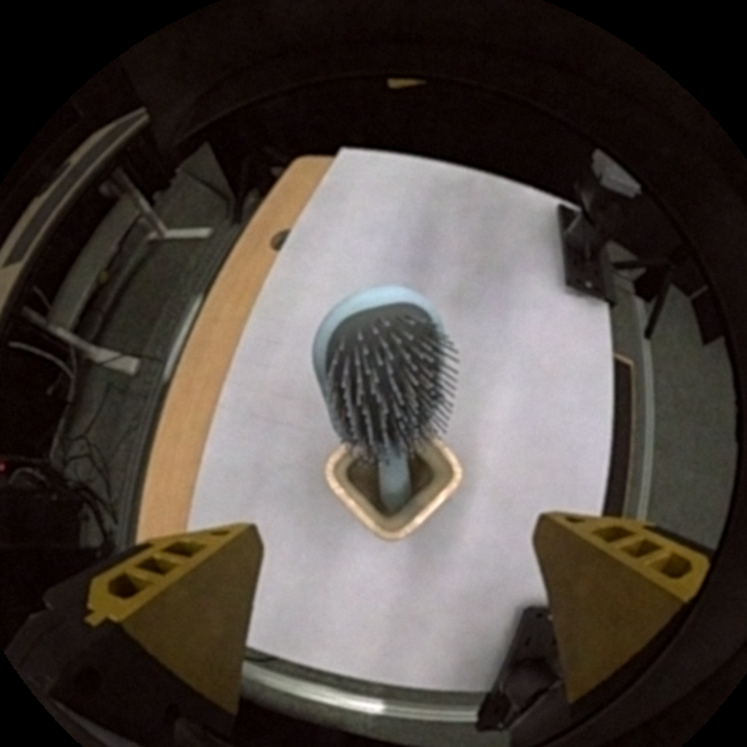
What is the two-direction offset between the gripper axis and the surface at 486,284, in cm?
Right: 13.1 cm, up: 9.1 cm.
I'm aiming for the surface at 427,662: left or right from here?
Right.
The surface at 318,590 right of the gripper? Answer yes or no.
No.
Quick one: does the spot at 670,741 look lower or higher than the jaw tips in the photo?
Lower.
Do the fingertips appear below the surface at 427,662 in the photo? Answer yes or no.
No.
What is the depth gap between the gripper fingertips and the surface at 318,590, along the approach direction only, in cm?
12.6 cm.
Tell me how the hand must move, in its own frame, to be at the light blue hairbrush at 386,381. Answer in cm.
Left: 0.3 cm, up: 2.7 cm, forward: 8.1 cm.
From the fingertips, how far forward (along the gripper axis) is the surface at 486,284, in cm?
33.6 cm.
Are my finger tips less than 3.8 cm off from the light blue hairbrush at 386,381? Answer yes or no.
No.
